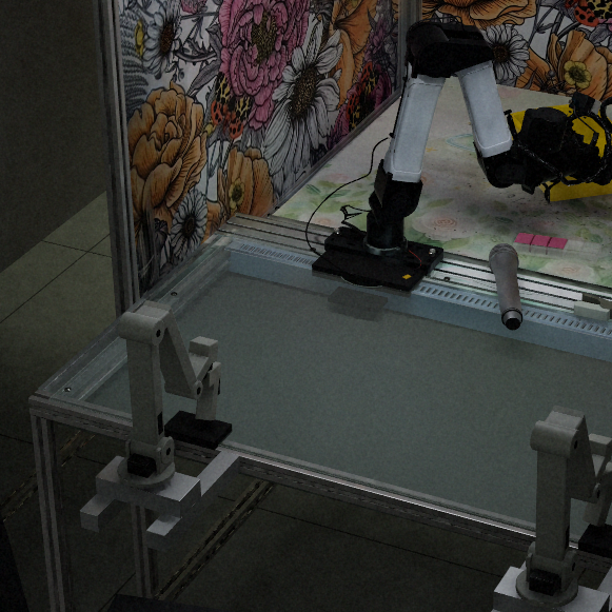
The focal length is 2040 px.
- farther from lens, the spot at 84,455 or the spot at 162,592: the spot at 84,455
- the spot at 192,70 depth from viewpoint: 11.2 feet
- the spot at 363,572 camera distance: 13.2 feet
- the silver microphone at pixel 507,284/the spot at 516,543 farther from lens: the silver microphone at pixel 507,284
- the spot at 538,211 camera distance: 12.0 feet
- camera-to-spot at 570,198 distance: 12.1 feet
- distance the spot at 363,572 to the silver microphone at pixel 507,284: 3.0 feet
